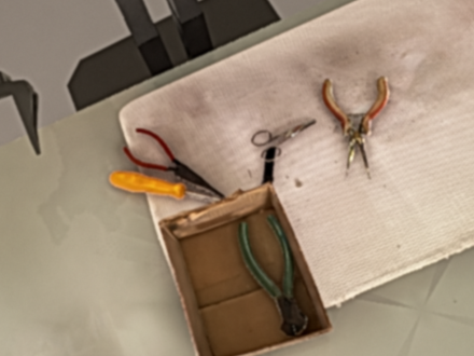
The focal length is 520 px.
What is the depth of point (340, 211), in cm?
62.9
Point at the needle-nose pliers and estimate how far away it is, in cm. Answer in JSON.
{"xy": [379, 104], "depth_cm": 65.9}
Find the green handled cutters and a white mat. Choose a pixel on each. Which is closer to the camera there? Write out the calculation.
Green handled cutters: pixel (290, 305), depth ≈ 57.5 cm
White mat: pixel (428, 123), depth ≈ 65.0 cm
Comparison: 57.5 < 65.0
Closer: green handled cutters
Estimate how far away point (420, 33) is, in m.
0.70
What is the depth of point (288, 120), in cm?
69.3
